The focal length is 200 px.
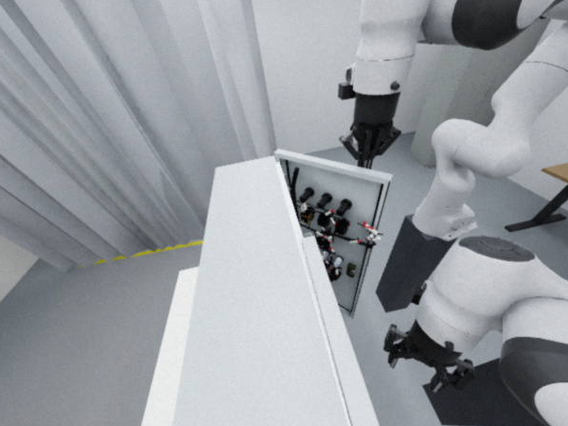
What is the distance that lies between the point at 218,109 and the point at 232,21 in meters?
0.57

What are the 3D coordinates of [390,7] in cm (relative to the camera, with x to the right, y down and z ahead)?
(13.8, -26.5, 25.1)

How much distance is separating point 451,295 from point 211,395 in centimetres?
32.9

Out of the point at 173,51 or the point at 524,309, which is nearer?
the point at 524,309

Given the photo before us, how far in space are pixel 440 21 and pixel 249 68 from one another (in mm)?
1511

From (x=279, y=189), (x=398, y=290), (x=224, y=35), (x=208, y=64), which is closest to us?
(x=279, y=189)

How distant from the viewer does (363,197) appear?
0.49 metres

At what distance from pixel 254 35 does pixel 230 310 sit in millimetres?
1772

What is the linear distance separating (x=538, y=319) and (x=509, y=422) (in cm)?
70.2

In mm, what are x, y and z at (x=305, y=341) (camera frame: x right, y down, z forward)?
(24, 141, 217)

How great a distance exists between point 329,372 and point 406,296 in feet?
3.88

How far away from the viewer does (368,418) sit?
16.8 cm

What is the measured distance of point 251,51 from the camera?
140.5cm

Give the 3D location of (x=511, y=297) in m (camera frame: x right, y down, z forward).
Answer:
(0.291, 0.108, 0.243)

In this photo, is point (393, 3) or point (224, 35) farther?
point (224, 35)

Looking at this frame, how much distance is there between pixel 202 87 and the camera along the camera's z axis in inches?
59.84

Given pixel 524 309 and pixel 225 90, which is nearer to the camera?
pixel 524 309

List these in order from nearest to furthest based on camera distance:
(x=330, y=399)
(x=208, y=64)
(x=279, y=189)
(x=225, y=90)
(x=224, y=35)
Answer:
(x=330, y=399), (x=279, y=189), (x=224, y=35), (x=208, y=64), (x=225, y=90)

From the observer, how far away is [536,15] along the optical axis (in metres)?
0.22

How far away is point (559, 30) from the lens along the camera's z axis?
411 millimetres

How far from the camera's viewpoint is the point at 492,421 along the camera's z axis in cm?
60.9

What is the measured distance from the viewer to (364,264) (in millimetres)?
619

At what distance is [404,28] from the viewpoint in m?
0.26
